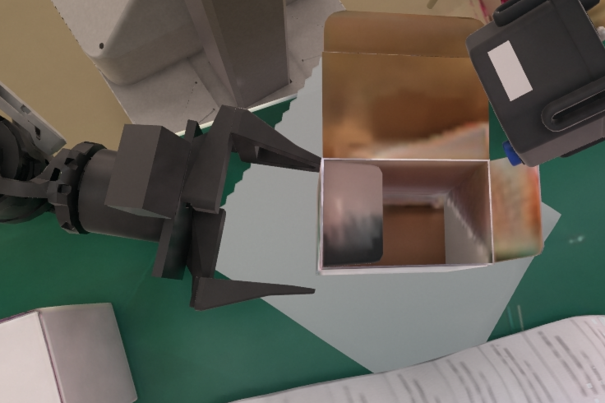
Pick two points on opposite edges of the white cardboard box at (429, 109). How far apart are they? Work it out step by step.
Physical span ≈ 20.0 cm
Endpoints: (429, 15), (429, 272)
Span in pixels = 272 - 15 = 257 px
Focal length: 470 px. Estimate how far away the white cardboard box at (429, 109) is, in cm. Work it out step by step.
Distance from the camera = focal length * physical span / span in pixels = 470 * 20.0 / 257 = 36.6 cm
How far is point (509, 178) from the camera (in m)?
0.29
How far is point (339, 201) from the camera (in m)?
0.29
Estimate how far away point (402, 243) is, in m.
0.39
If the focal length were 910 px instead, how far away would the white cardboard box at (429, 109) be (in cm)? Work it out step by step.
Distance from the camera = focal length * physical span / span in pixels = 910 * 20.0 / 257 = 70.8 cm
